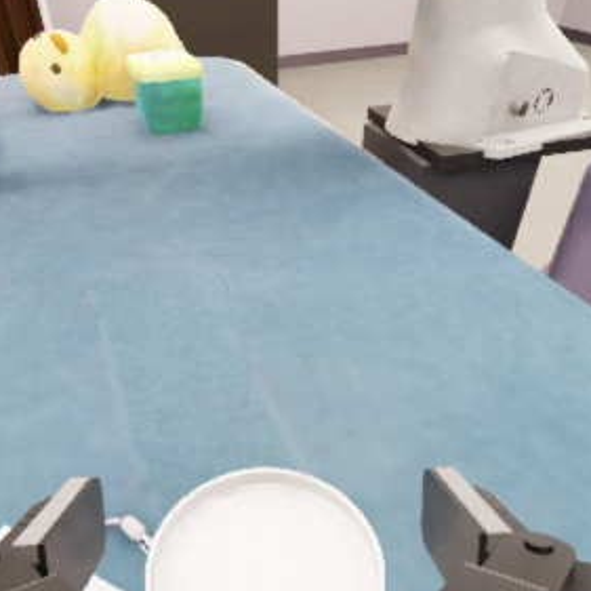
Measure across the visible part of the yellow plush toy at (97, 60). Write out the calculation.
Real span ≈ 19.4 cm
Edges: (31, 96), (169, 21)
Span in the image = √((169 − 31)² + (96 − 21)²) = 157 px
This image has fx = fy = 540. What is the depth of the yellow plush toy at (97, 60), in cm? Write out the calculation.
Depth = focal length × real span ÷ span in the image = 540 × 19.4 ÷ 157 = 66.7 cm
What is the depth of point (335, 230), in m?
0.434
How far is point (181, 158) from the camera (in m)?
0.556
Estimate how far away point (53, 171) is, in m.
0.537
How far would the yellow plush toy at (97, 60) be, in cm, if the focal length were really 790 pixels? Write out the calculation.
Depth = focal length × real span ÷ span in the image = 790 × 19.4 ÷ 157 = 97.6 cm
